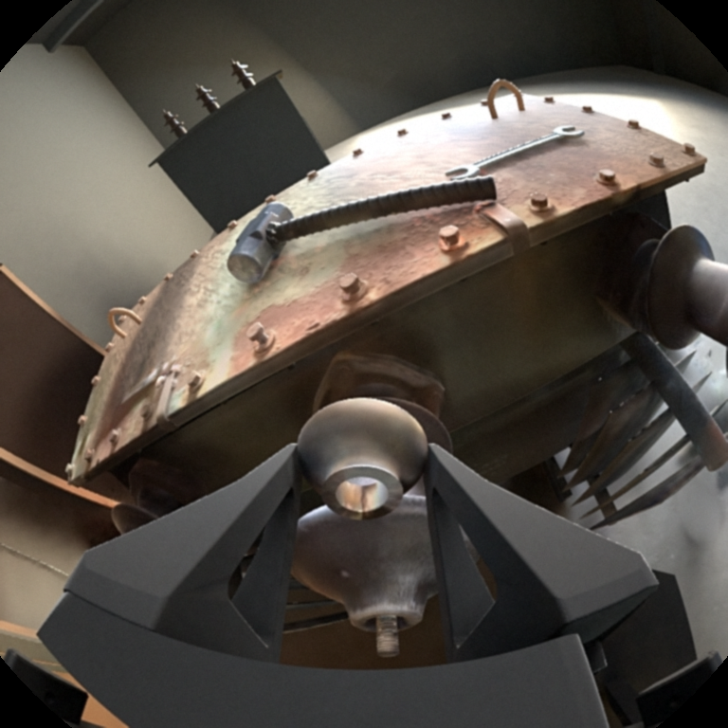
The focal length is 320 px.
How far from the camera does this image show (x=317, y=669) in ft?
0.07

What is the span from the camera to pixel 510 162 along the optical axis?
0.29 metres

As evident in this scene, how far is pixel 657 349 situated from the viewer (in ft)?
1.16

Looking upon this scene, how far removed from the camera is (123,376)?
0.43 metres

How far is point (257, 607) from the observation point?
66 millimetres

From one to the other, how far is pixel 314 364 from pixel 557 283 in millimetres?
277

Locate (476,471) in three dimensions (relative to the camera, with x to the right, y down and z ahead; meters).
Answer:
(0.290, 0.278, 0.765)

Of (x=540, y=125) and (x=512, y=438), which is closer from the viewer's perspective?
(x=540, y=125)

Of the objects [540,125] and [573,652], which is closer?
[573,652]

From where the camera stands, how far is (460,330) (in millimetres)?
320

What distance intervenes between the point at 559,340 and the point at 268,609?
1.238ft

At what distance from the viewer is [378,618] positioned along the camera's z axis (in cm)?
14.3

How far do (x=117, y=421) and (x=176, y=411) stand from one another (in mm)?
172

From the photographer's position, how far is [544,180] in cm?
24.9

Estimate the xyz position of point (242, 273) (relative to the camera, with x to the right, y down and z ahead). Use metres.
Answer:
(-0.138, -0.103, 0.337)

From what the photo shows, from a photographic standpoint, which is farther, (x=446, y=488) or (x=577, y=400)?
(x=577, y=400)

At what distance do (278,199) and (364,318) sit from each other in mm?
405
